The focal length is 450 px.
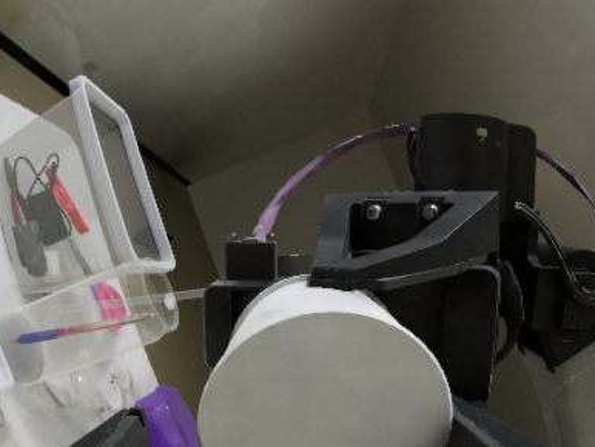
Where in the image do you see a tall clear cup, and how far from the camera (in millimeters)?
[97,321], 344 millimeters

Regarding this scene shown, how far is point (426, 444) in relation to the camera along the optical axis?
0.256 ft

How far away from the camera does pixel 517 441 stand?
0.206 feet

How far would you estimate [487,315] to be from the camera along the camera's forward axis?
155mm

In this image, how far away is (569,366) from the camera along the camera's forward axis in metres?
0.240

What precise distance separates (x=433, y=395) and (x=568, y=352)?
21.8 centimetres

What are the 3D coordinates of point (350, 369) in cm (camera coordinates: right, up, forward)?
(1.0, -2.6, 7.7)

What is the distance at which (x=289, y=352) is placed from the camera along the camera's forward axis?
0.077m

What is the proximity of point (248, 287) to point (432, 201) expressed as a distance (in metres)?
0.087

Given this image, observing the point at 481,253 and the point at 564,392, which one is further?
the point at 564,392

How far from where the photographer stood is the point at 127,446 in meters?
0.076

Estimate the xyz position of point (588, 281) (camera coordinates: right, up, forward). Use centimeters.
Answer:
(16.5, -3.3, 21.9)

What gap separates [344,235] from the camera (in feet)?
0.460

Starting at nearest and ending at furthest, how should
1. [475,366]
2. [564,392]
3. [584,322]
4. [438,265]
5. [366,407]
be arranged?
[366,407], [438,265], [475,366], [584,322], [564,392]

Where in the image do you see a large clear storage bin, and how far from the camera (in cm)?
[71, 176], 43.4 cm

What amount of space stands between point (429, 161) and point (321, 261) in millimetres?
157

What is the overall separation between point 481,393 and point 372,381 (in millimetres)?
104

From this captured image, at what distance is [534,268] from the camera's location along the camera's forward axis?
0.229 meters

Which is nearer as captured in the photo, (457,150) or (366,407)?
(366,407)
